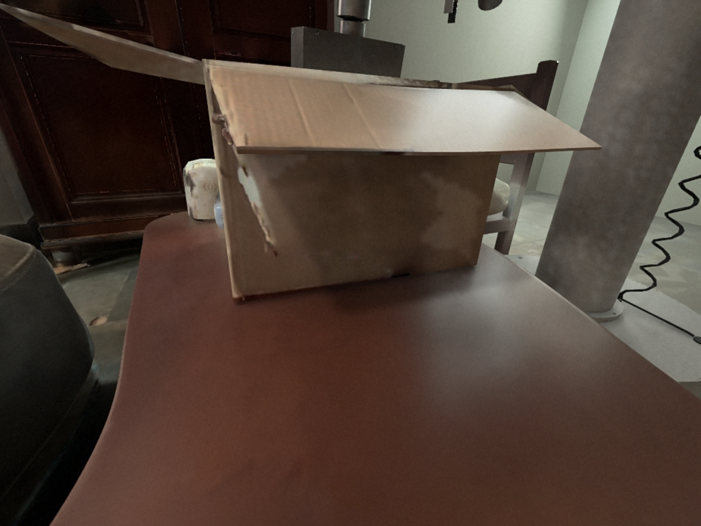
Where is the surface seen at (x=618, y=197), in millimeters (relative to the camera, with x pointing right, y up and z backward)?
(479, 117, -543)

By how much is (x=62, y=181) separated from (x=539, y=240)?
2.483 meters

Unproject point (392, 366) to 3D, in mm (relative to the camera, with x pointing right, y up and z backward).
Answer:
(47, -116, -341)

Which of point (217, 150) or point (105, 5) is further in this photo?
point (105, 5)

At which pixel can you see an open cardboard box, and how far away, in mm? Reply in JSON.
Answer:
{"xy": [333, 173], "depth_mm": 418}

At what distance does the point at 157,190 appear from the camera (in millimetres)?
1431

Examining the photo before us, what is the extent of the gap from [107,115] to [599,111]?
1655mm

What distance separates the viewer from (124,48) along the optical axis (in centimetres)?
33.1

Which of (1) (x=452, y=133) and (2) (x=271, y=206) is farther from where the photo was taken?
(2) (x=271, y=206)

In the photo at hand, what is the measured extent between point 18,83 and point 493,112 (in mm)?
1641

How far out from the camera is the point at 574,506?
0.219m

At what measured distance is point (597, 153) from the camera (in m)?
0.547

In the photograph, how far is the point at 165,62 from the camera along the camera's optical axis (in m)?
0.367

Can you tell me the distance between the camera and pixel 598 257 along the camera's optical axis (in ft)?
1.935

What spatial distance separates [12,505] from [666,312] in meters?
1.357

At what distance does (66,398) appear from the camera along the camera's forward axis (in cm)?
59.2

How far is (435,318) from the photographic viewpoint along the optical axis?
0.426m

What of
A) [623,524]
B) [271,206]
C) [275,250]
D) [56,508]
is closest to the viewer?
[623,524]
